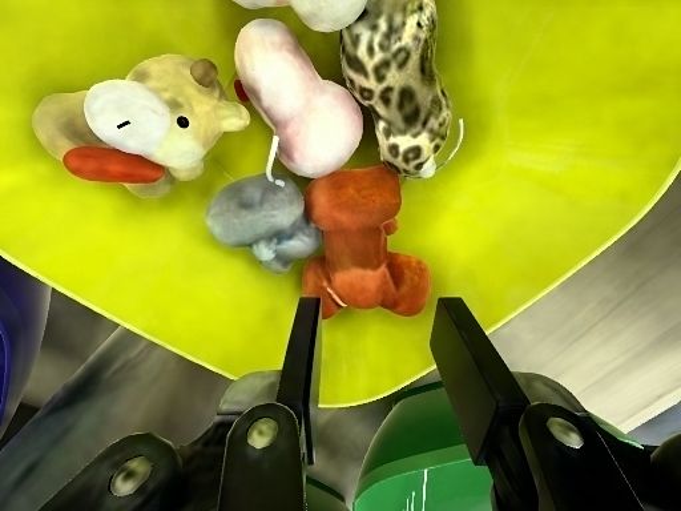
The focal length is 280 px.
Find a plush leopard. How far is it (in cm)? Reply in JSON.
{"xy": [394, 47], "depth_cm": 10.0}
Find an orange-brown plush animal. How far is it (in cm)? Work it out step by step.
Position in the image: (369, 274)
Edges: (361, 169), (367, 309)
Size in pixels = √((367 - 361)² + (309 - 169)²) = 140 px
Real size ≈ 6.6 cm
Distance = focal length · real size / size in pixels = 280 · 6.6 / 140 = 13.2 cm
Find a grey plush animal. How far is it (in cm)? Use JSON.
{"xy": [270, 232], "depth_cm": 12.7}
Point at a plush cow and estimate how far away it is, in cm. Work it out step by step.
Position in the image: (148, 155)
Edges: (125, 78), (167, 192)
Size in pixels = √((167 - 125)² + (192 - 78)²) = 121 px
Real size ≈ 4.1 cm
Distance = focal length · real size / size in pixels = 280 · 4.1 / 121 = 9.5 cm
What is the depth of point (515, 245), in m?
0.125
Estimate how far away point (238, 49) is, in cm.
10.4
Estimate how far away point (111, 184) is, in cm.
12.5
